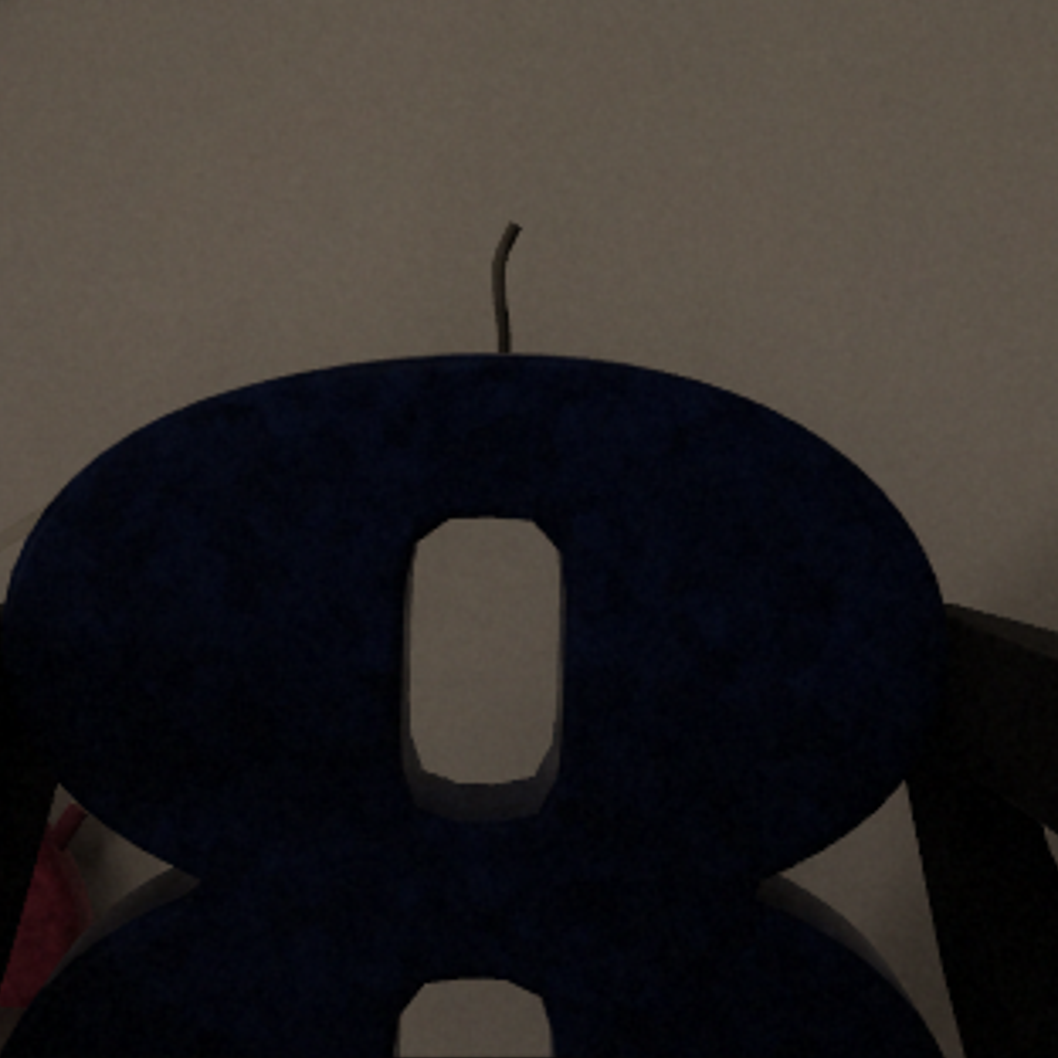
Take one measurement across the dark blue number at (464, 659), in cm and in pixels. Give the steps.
Real size ≈ 6.3 cm
Edge pixels: (3, 614), (942, 706)
Apparent size = √((942 − 3)² + (706 − 614)²) = 943 px
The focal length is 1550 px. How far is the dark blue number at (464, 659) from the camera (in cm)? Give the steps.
Distance = focal length × real size ÷ apparent size = 1550 × 6.3 ÷ 943 = 10.4 cm
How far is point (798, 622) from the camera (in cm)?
10.4
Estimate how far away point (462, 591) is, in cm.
18.7
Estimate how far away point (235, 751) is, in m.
0.103
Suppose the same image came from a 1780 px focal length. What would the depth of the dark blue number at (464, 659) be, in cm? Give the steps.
Distance = focal length × real size ÷ apparent size = 1780 × 6.3 ÷ 943 = 11.9 cm
